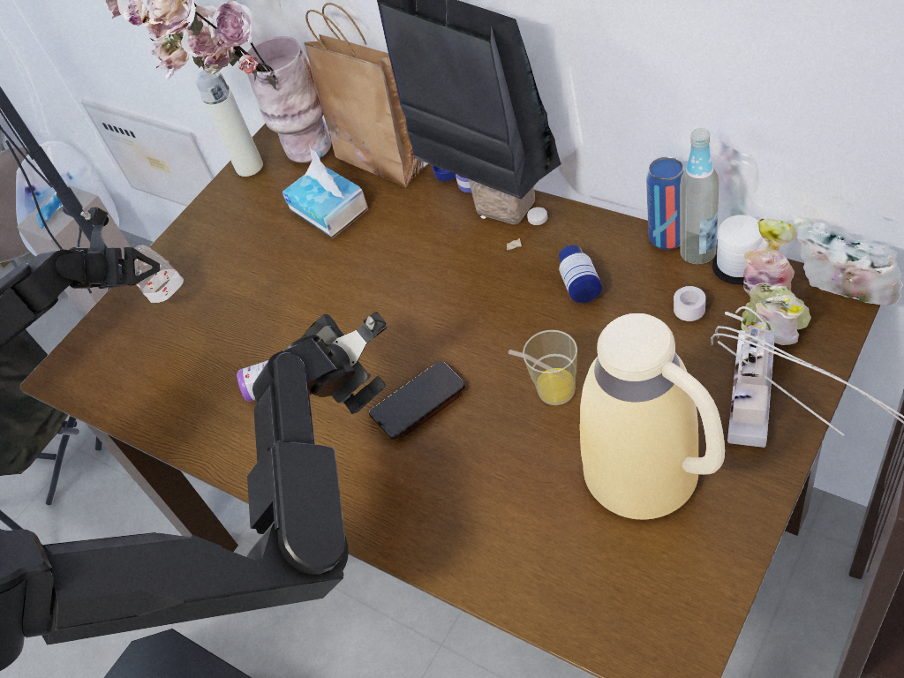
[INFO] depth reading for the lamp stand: 7 feet
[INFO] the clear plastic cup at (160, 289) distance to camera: 6 feet
